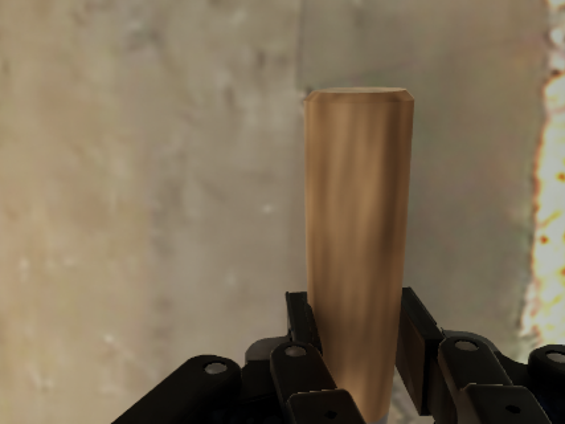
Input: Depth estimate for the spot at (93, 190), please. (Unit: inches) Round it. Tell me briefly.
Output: That's 7 in.
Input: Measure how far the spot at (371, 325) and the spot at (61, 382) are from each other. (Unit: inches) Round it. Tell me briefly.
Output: ~5 in
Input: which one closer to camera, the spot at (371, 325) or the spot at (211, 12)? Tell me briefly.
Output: The spot at (371, 325) is nearer.
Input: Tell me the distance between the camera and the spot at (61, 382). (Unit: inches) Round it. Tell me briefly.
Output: Roughly 8 in.
